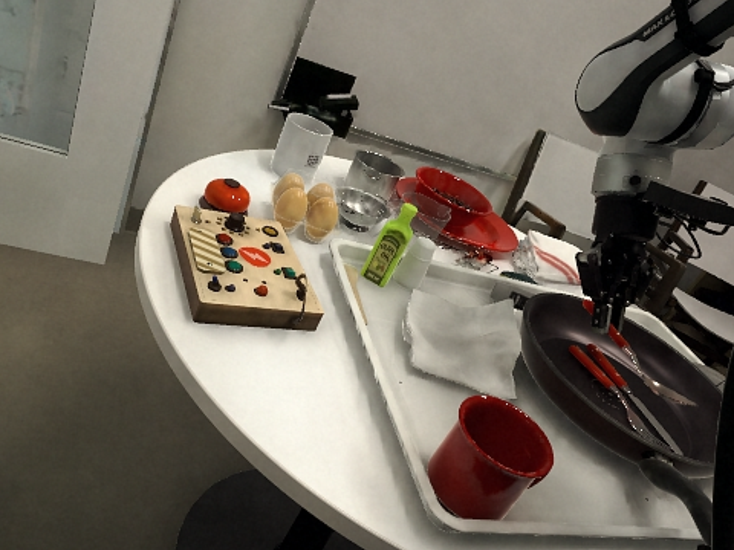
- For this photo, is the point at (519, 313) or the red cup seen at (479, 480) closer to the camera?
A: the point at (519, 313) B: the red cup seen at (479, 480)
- B
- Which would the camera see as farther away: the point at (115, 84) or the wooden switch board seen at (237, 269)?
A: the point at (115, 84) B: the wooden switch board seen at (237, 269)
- A
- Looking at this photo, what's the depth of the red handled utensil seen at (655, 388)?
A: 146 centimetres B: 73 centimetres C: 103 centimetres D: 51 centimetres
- B
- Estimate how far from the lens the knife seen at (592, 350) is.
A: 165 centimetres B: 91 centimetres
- B
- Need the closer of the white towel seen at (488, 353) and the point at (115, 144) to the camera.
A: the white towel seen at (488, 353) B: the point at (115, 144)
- A
